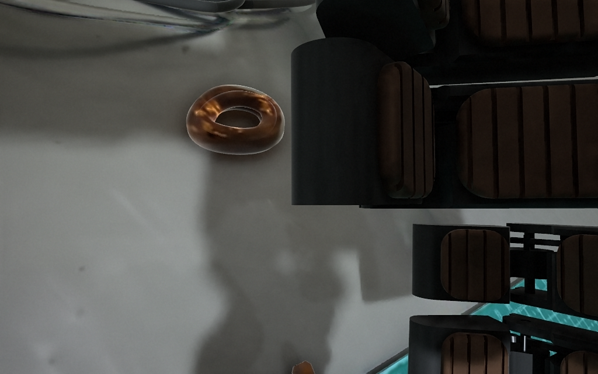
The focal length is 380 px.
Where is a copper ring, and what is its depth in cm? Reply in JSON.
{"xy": [247, 140], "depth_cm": 15.3}
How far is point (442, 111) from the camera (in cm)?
7.3
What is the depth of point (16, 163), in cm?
12.0
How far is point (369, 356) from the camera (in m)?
0.14
